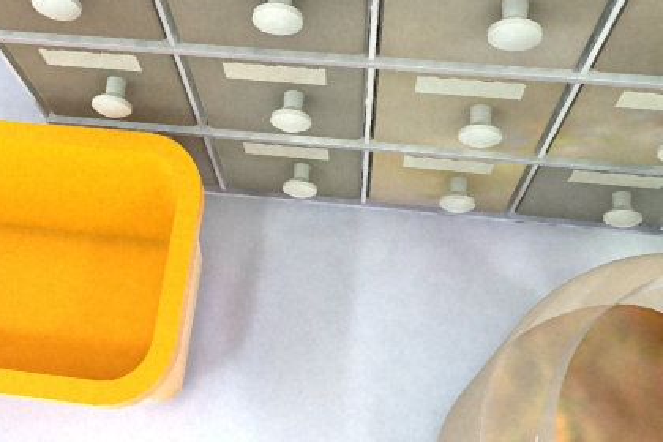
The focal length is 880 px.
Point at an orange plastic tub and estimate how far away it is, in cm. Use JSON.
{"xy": [103, 258], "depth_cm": 47.4}
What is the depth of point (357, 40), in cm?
32.1
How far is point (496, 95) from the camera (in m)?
0.345
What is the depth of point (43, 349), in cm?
45.7
